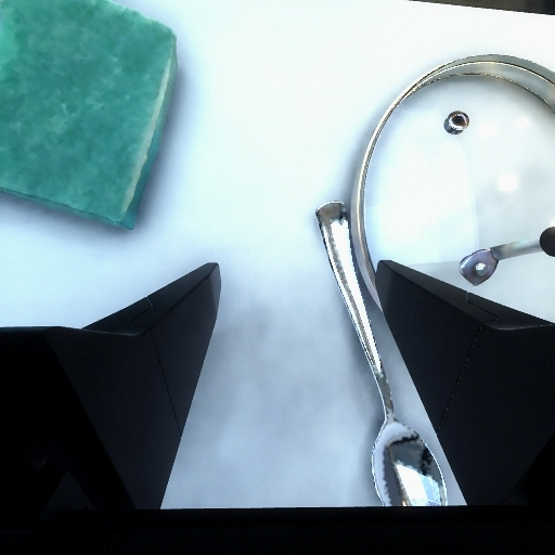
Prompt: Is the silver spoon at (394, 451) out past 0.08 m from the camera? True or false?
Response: true

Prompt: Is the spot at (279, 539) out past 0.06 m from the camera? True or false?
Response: false

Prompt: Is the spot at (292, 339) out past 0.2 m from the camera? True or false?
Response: false

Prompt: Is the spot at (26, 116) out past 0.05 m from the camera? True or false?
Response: true

